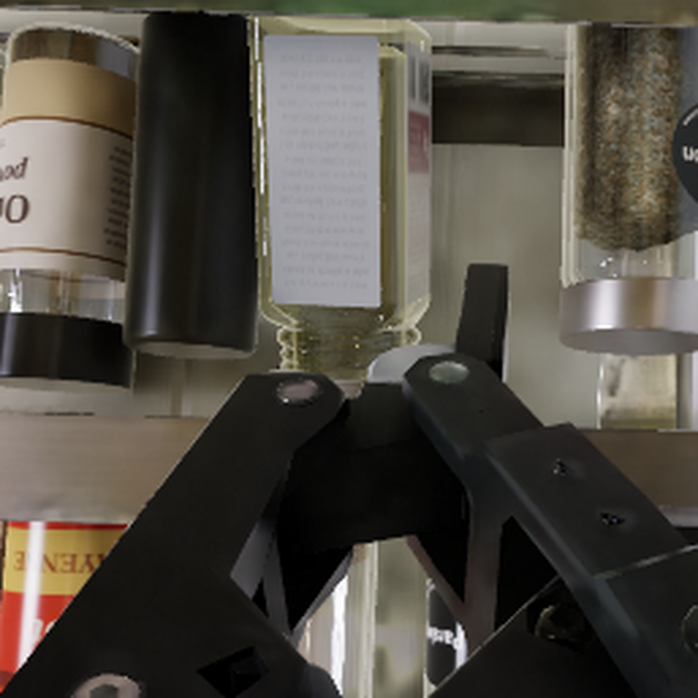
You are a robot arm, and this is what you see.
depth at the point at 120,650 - 81 millimetres
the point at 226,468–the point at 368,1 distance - 164 millimetres
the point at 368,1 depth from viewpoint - 235 millimetres
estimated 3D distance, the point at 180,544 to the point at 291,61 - 189 millimetres
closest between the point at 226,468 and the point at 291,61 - The point at 226,468
